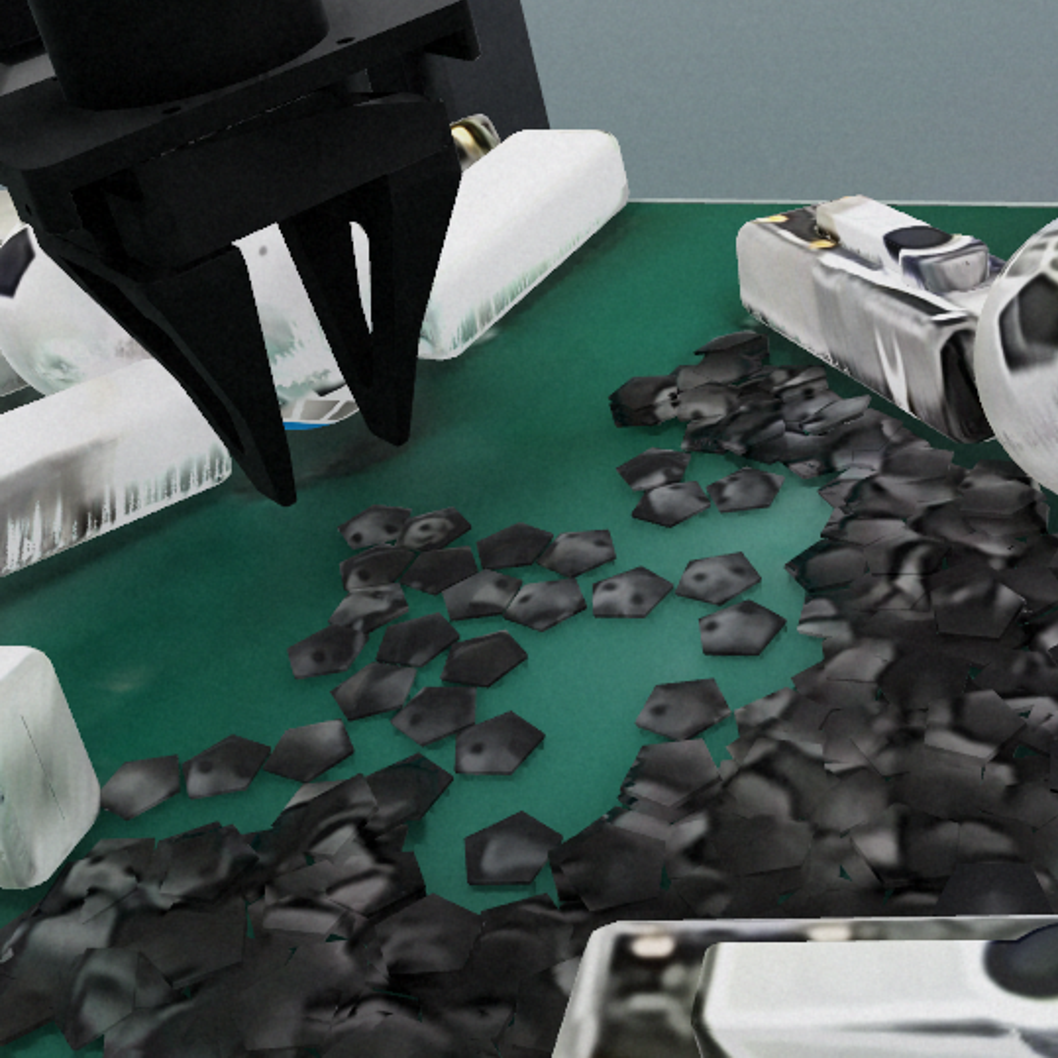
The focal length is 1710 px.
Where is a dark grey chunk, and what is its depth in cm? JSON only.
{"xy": [711, 880], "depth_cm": 28.1}
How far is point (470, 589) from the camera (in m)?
0.375
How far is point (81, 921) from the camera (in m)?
0.305
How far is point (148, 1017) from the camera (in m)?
0.283
